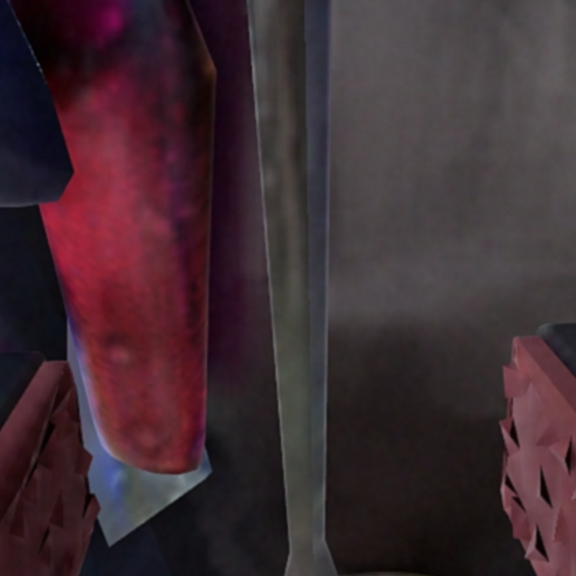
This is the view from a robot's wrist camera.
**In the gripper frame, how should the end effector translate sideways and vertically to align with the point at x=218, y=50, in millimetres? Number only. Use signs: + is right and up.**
(-11, +28)

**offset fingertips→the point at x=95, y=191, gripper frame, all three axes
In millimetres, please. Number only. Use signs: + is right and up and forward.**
(-33, +4, +89)

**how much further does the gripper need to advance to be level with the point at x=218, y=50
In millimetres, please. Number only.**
97

